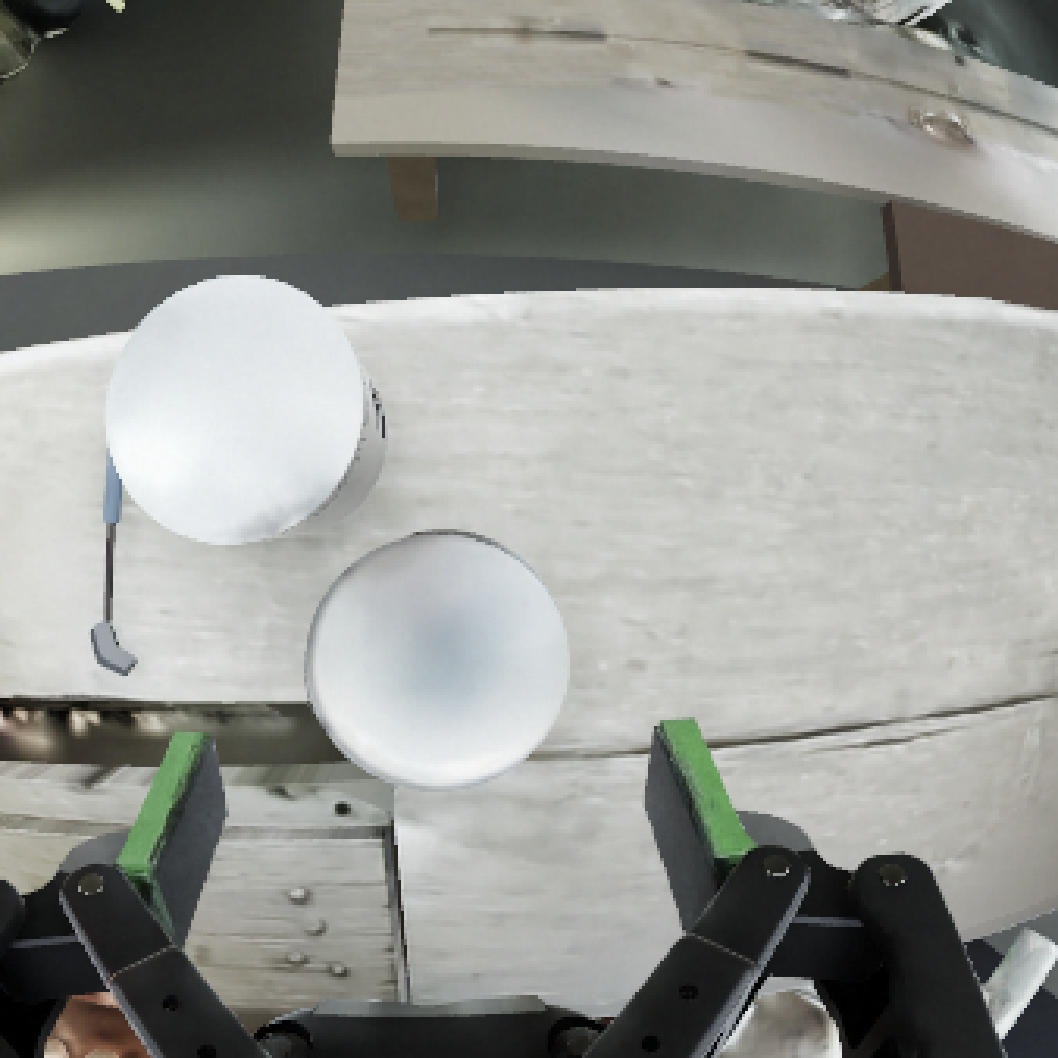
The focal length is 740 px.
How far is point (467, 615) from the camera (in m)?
0.178
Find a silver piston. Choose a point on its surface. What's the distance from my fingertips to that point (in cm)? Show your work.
Where the fingertips would meet: at (432, 733), depth ≈ 15.4 cm
Silver piston: at (236, 427), depth ≈ 17.3 cm
Forward = object depth - fingertip depth = 17.3 - 15.4 = 1.9 cm
Right of the fingertips ≈ -4.8 cm
Down from the fingertips ≈ -6.8 cm
Straight-line distance = sqrt(forward^2 + right^2 + down^2) = sqrt(1.9^2 + (-4.8)^2 + (-6.8)^2) = 8.5 cm
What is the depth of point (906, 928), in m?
0.077
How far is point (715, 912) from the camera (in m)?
0.088
